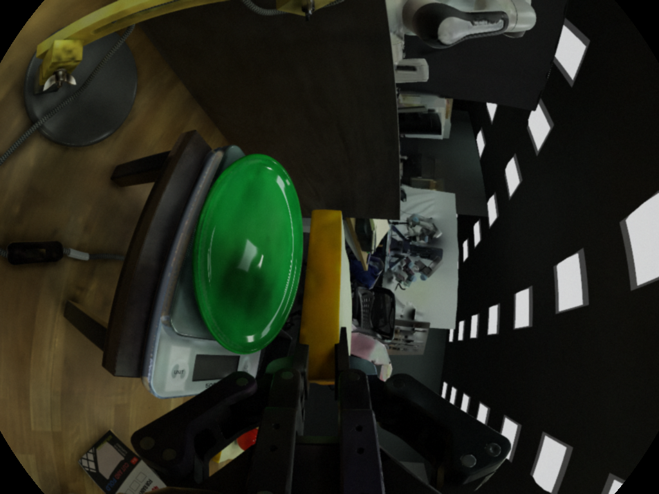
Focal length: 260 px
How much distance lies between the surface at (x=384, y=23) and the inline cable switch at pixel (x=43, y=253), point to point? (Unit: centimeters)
I'd say 39.1 centimeters.
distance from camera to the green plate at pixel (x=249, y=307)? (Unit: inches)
Estimated at 8.4 inches.
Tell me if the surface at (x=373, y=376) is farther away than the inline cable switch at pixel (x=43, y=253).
Nope
